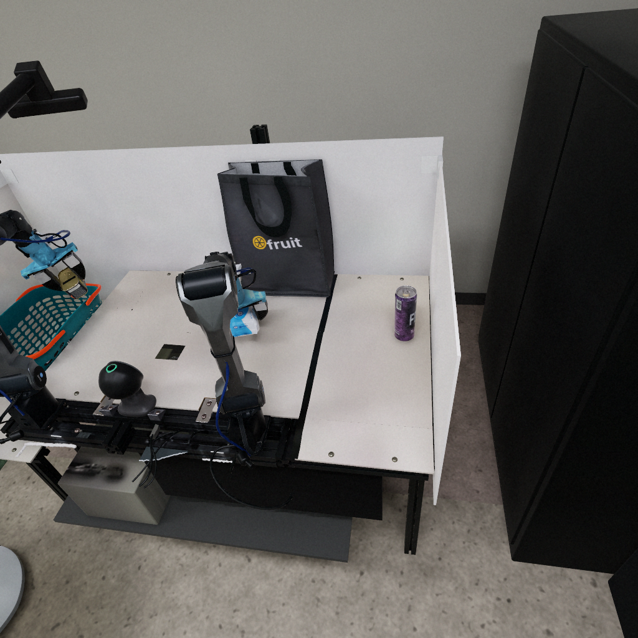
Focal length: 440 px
the purple drink can at pixel (409, 299) observed depth ... 1.1 metres.
farther one between the teal basket at pixel (20, 314) and the rounded black scanner at pixel (128, 378) ... The teal basket.
the food tin at pixel (78, 285) distance from viewpoint ... 1.3 metres.
3D dist the rounded black scanner at pixel (128, 378) to the food tin at pixel (78, 285) ... 0.5 metres.
